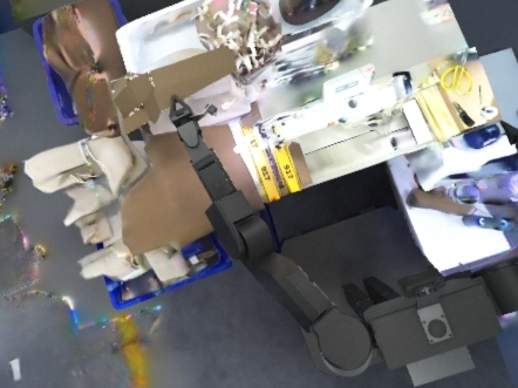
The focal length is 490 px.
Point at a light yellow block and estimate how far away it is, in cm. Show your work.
Location: (445, 123)
Opposite edges: (425, 90), (449, 138)
Apparent size = √((449 - 425)² + (138 - 90)²) = 54 px
Real size ≈ 18.1 cm
Distance from the camera = focal length · real size / apparent size = 490 · 18.1 / 54 = 164.2 cm
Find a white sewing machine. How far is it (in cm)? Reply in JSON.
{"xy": [340, 93], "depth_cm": 153.1}
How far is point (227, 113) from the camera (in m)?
1.759
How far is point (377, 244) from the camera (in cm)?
214.2
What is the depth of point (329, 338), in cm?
111.9
